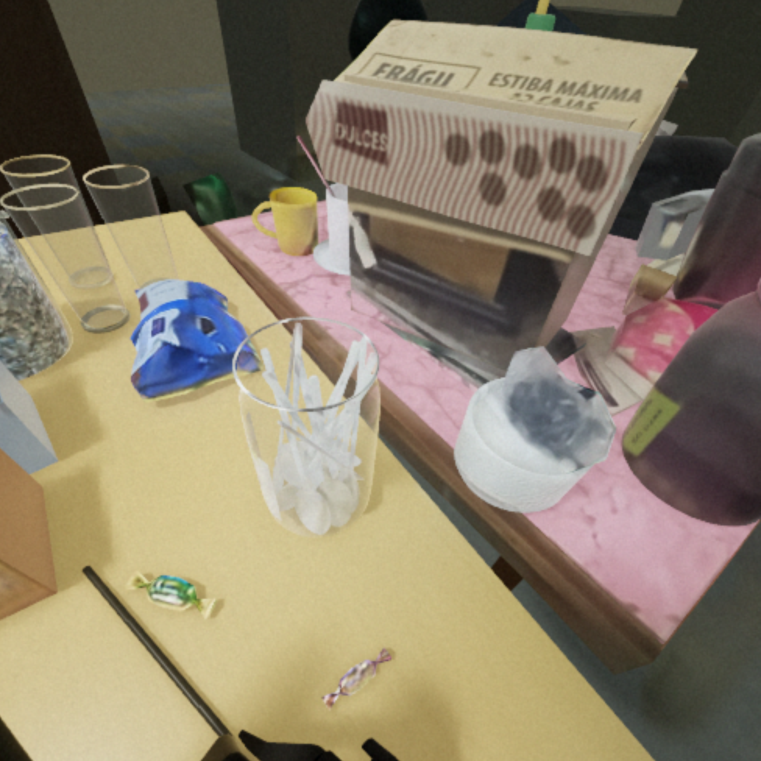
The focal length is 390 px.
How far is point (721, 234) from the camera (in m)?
0.506
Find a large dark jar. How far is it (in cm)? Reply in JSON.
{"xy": [730, 426], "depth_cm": 28.6}
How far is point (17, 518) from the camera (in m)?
0.281
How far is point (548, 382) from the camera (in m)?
0.343
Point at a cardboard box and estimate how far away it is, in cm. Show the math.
Location: (465, 181)
Opposite edges: (315, 97), (615, 215)
Span in pixels = sqrt((615 - 315)**2 + (215 - 97)**2) = 322 px
Actual span ~ 25.2 cm
Distance from the camera = focal length * actual span / span in pixels = 390 * 25.2 / 322 = 30.5 cm
